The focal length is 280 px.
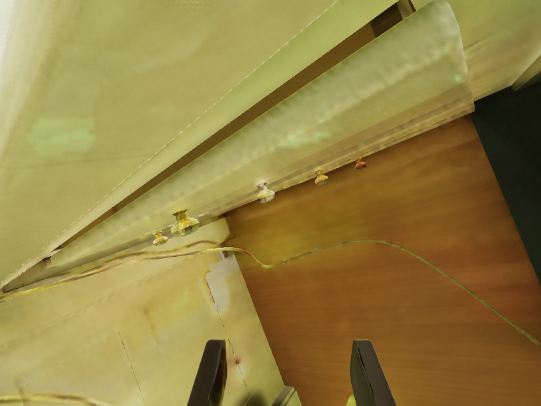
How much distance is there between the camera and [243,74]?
76mm

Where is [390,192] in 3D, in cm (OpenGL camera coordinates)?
(39.6, 3.7, -90.4)

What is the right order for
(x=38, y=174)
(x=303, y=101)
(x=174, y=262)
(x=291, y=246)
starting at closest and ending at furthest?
(x=38, y=174) < (x=303, y=101) < (x=174, y=262) < (x=291, y=246)

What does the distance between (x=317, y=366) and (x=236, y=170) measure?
1.363 meters

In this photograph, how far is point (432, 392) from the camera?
983 mm

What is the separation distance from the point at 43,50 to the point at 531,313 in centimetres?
109.2

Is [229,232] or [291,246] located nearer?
[291,246]

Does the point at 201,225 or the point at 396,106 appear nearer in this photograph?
the point at 396,106

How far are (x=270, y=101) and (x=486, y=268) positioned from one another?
88.4cm

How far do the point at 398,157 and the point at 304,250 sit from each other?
52.7 cm

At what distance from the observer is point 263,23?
0.058m

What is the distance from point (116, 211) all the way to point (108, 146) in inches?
16.65

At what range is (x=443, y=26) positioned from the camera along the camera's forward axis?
0.277 ft

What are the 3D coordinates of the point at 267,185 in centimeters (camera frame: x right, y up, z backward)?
(-0.6, 3.2, -50.8)

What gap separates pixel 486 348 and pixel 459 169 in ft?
1.836

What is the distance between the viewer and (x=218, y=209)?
60.5cm

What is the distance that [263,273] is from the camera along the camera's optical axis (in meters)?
1.345

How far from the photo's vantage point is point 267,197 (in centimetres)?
40.1

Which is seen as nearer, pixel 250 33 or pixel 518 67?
pixel 250 33

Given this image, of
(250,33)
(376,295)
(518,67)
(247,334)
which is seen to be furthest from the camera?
(247,334)

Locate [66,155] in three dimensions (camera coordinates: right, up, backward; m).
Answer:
(-0.061, 0.014, -0.085)

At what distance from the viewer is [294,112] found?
0.402 ft

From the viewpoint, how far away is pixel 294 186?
44.25 inches
